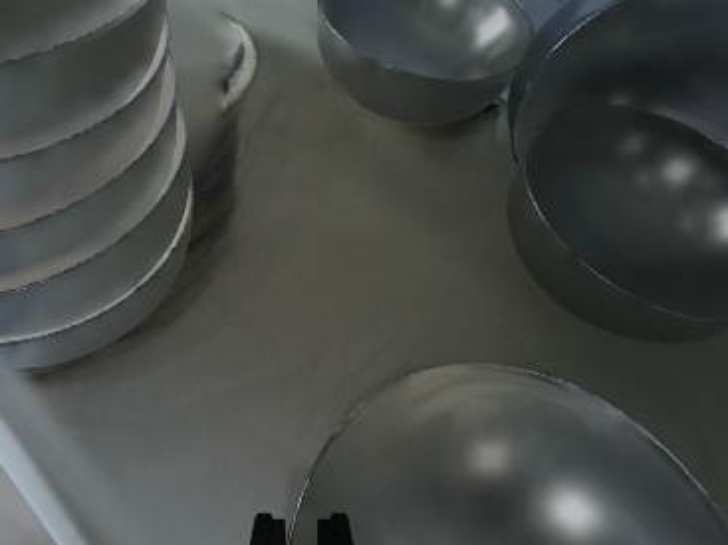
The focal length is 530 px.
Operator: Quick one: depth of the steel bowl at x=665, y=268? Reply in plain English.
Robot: It's about 0.268 metres away.
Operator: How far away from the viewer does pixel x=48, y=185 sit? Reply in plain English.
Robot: 0.111 metres.
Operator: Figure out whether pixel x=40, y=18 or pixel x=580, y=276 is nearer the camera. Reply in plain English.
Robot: Pixel x=40, y=18 is nearer.
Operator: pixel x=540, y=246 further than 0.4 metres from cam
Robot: no
